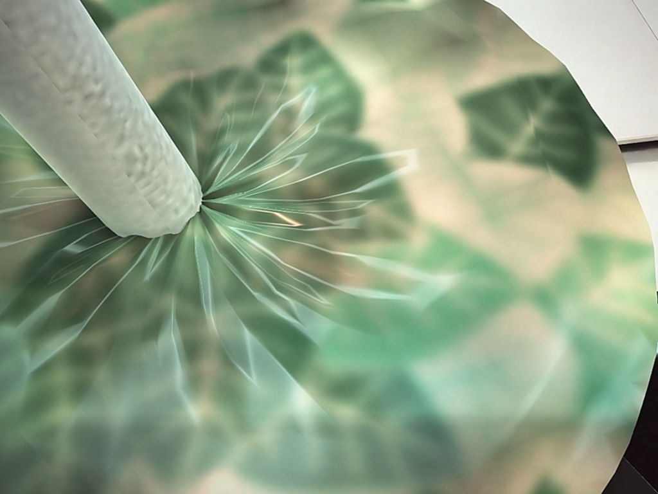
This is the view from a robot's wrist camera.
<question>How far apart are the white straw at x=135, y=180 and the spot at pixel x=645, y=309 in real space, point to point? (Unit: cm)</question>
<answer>Around 5 cm</answer>
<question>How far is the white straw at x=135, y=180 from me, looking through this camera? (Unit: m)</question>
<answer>Around 0.06 m</answer>
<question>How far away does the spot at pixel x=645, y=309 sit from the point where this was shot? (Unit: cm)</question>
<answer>Around 6 cm</answer>
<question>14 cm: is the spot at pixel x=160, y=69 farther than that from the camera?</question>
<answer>No</answer>
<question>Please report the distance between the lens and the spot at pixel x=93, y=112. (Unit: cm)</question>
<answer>Around 6 cm</answer>
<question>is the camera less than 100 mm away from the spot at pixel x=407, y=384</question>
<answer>Yes</answer>
